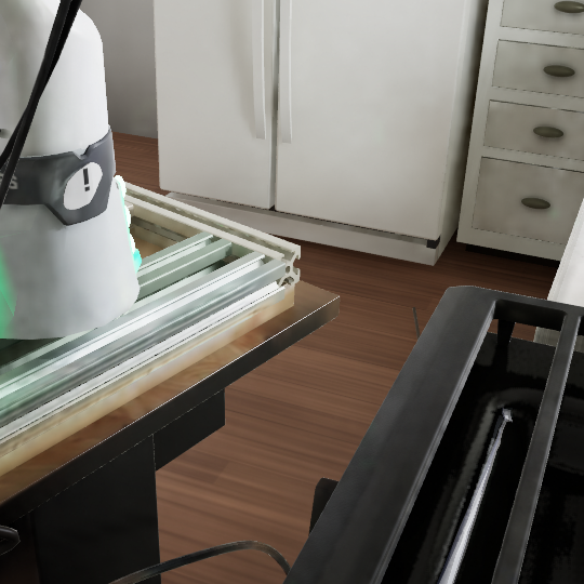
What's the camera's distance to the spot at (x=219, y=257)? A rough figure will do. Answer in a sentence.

From the look of it, the spot at (x=219, y=257) is 0.89 metres from the camera.

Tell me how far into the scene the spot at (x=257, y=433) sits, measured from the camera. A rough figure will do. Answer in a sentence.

From the lens, the spot at (x=257, y=433) is about 1.97 metres away.

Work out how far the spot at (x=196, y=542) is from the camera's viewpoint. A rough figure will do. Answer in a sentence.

In camera coordinates, the spot at (x=196, y=542) has a depth of 1.67 metres.

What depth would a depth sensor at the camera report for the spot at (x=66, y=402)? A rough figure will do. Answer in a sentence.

Seen from the camera, the spot at (x=66, y=402) lies at a depth of 0.70 metres.

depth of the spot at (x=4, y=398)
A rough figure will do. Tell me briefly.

The depth at the spot at (x=4, y=398) is 0.65 metres.

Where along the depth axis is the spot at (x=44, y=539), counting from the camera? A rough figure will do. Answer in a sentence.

The z-distance from the camera to the spot at (x=44, y=539) is 0.71 metres.

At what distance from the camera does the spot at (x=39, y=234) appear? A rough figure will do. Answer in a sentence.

The distance from the camera to the spot at (x=39, y=234) comes out to 0.66 metres.

